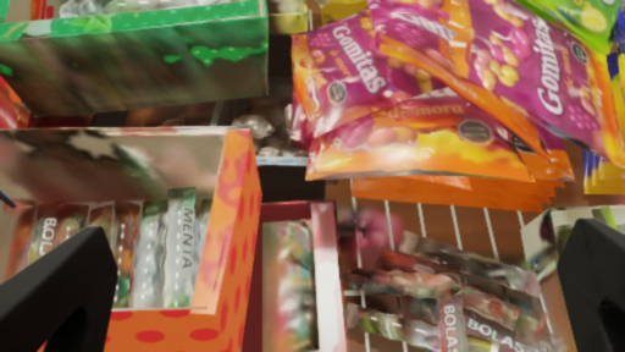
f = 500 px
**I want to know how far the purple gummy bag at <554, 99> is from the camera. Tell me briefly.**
That's 303 mm.

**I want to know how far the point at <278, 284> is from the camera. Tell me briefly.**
That's 321 mm.

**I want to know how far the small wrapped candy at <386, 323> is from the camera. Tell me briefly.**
That's 339 mm.

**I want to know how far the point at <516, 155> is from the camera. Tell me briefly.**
That's 282 mm.

